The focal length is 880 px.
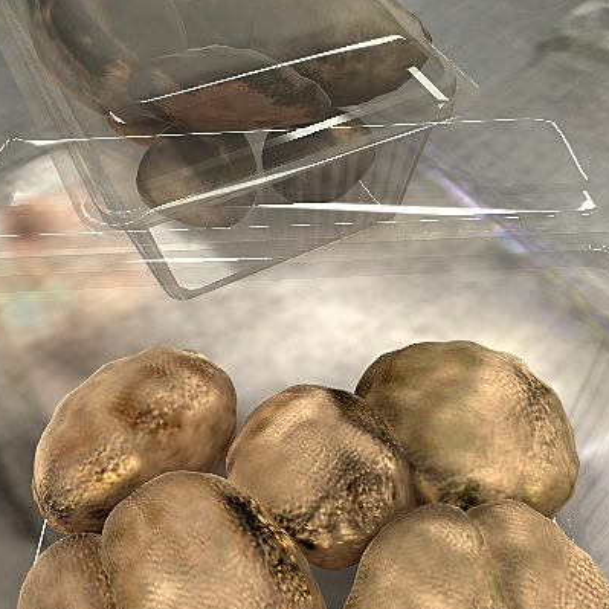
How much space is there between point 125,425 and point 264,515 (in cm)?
3.5

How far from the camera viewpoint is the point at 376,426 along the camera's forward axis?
7.57 inches

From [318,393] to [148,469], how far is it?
0.129ft

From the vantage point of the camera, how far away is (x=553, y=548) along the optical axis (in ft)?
0.562

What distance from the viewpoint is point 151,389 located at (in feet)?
0.642

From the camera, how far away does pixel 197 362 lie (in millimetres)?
206

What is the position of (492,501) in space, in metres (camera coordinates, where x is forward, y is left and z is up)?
(0.185, -0.039, -0.041)

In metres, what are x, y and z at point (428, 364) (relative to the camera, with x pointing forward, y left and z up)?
(0.197, -0.028, -0.013)

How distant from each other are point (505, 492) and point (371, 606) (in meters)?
0.035

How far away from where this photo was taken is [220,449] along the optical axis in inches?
8.10

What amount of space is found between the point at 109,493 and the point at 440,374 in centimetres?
7.3

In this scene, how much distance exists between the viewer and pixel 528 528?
17.5 cm

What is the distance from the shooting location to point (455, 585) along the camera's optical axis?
0.169 metres

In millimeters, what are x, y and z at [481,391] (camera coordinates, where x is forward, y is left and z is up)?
(188, -38, -19)

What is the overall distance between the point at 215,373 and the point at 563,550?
0.278 feet

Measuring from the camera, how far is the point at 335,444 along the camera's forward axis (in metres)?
0.189

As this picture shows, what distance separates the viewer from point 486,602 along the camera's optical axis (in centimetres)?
16.9

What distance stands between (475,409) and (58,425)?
89mm
